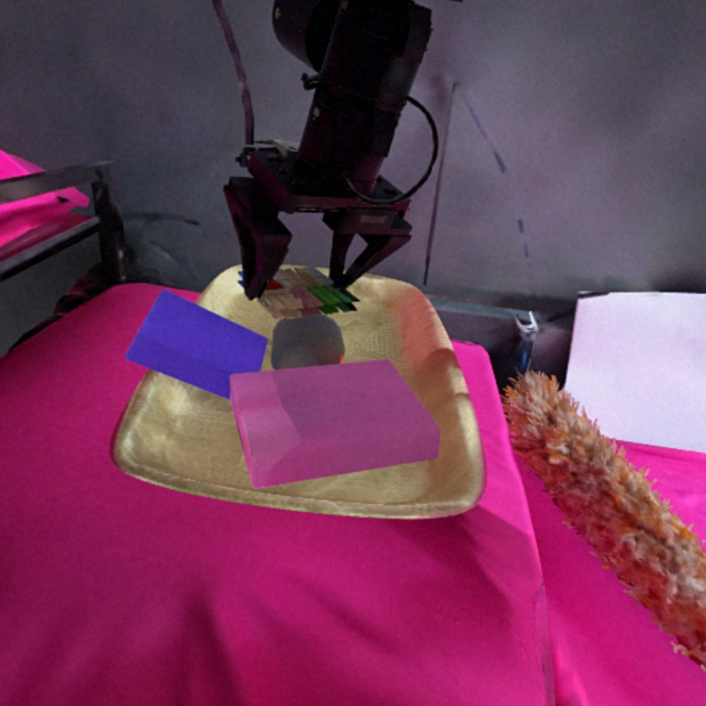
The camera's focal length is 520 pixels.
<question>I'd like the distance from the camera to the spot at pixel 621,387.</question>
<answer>59.6 cm</answer>
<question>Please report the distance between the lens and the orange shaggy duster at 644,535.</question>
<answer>42.9 cm</answer>
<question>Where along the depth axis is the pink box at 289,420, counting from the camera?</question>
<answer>32.9 cm</answer>
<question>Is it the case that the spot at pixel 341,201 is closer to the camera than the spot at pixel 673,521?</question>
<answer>Yes</answer>
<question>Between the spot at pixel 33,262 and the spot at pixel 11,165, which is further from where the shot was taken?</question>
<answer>The spot at pixel 11,165</answer>
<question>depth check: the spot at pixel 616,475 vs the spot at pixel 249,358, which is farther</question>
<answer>The spot at pixel 616,475</answer>
